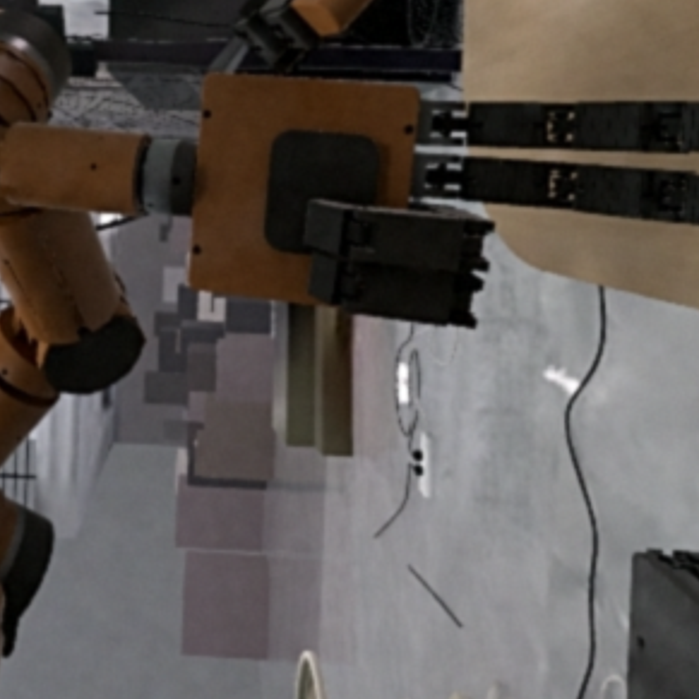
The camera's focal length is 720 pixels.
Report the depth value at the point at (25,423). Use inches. 26.5 inches
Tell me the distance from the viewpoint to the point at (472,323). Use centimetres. 38.2 centimetres
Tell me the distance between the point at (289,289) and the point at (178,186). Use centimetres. 8.5 centimetres
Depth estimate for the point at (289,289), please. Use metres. 0.408 metres
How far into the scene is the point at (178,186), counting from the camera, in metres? 0.384 metres
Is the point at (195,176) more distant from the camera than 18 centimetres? yes
